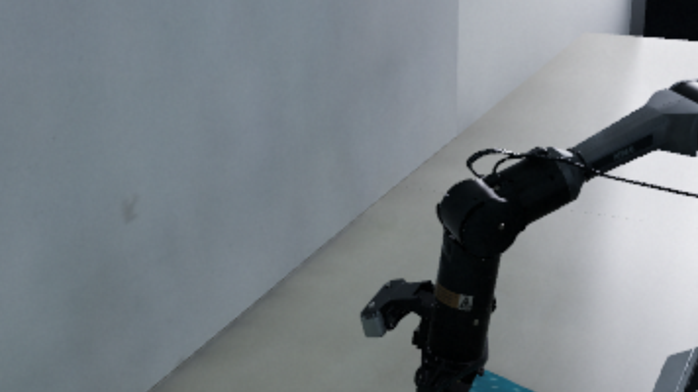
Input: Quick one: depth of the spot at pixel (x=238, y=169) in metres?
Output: 1.48
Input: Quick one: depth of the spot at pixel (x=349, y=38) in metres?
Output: 1.73
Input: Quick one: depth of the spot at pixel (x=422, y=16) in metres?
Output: 1.99
